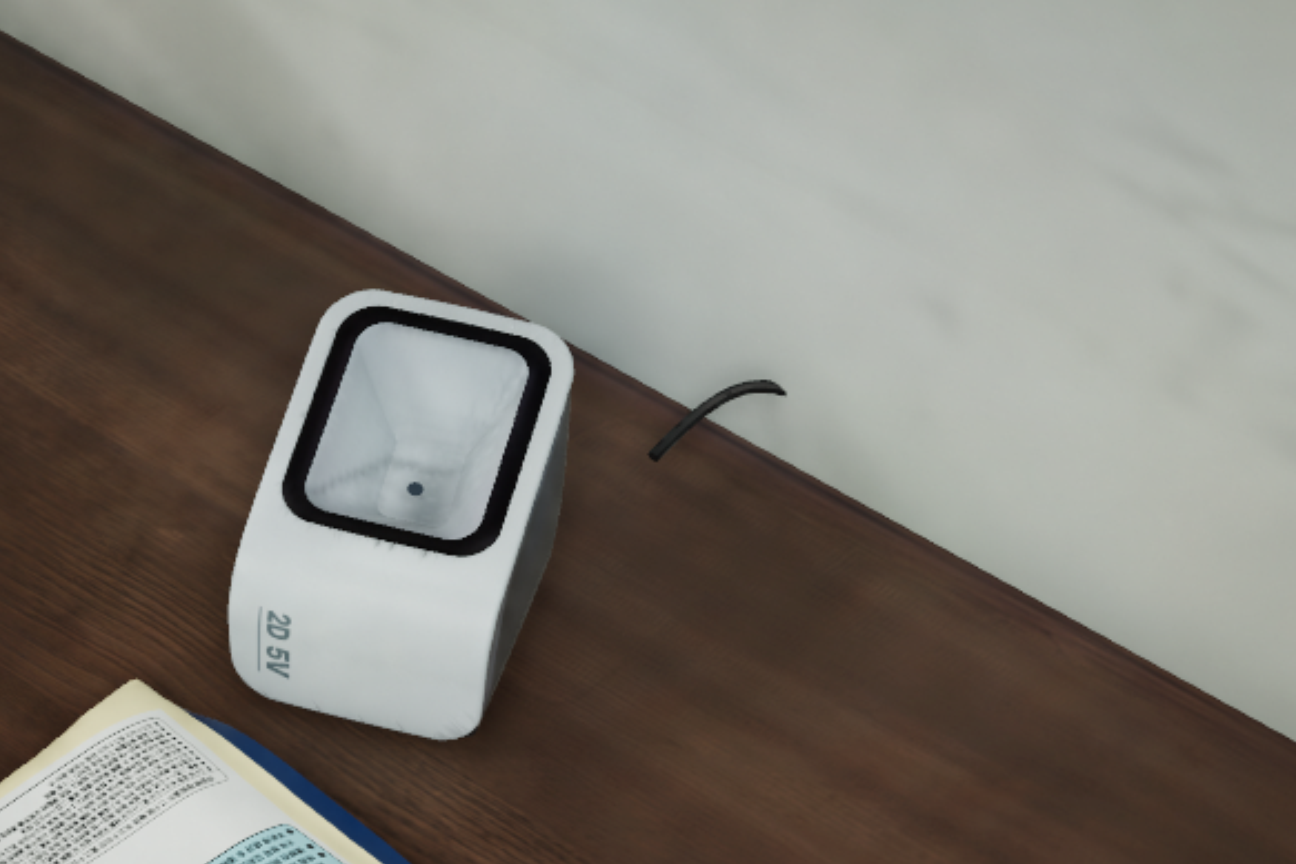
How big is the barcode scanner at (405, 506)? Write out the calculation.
True size ≈ 13.9 cm
Edge pixels: (353, 719), (456, 304)
Apparent size = √((456 - 353)² + (719 - 304)²) = 428 px
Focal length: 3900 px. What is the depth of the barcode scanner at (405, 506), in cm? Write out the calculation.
Depth = focal length · true size / apparent size = 3900 · 13.9 / 428 = 126.7 cm
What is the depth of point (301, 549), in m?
1.236
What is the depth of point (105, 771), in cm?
119.9
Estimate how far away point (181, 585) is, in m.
1.304
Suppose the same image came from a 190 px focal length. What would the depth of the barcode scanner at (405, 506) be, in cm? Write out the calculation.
Depth = focal length · true size / apparent size = 190 · 13.9 / 428 = 6.2 cm
